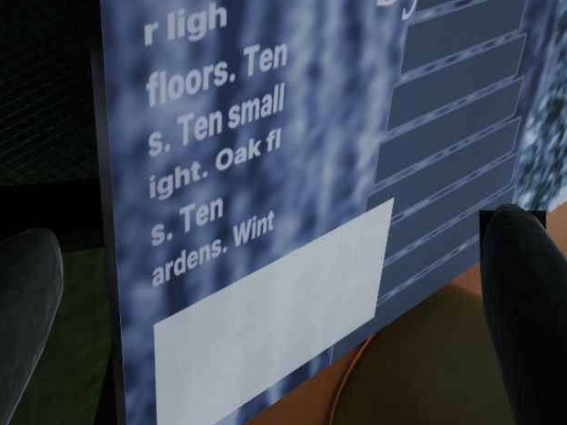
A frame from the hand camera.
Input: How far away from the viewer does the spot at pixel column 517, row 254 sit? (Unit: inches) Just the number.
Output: 4
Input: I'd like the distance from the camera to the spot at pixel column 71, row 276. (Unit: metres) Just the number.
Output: 0.82
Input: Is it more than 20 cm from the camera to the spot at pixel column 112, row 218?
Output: nope
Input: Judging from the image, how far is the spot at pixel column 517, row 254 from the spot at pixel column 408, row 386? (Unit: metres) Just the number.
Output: 0.19
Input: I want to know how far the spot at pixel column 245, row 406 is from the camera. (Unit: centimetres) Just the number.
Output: 21
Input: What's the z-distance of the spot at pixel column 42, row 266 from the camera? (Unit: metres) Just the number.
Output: 0.09
